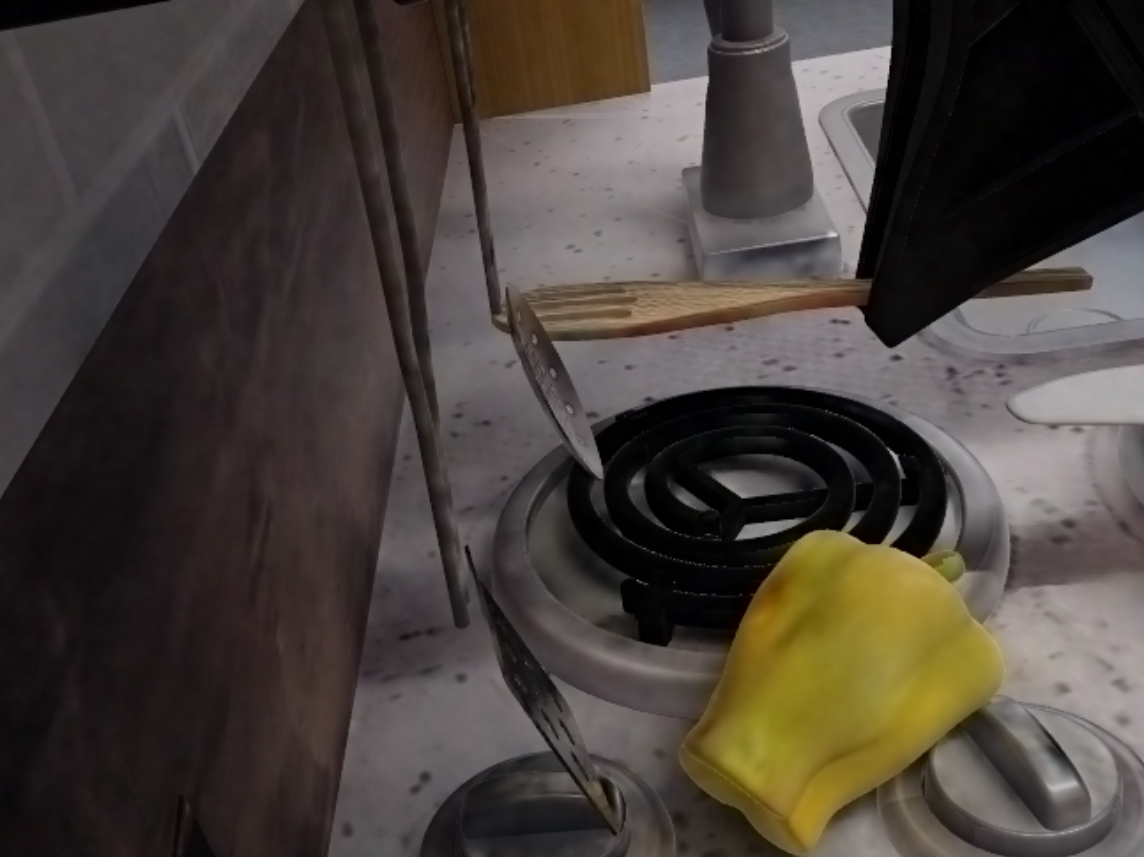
Q: how far away is the turner seen at (427, 424) from the camera in this shot
Answer in cm. Roughly is fine. Just the number.
A: 16
Q: how wide the yellow bell pepper seen at (821, 721) is? Answer in cm. Roughly is fine. Just the number.
A: 4
Q: Tell me which of the stove knob seen at (1017, 758) and the wooden utensil seen at (637, 299) sits nearer to the lens.
A: stove knob
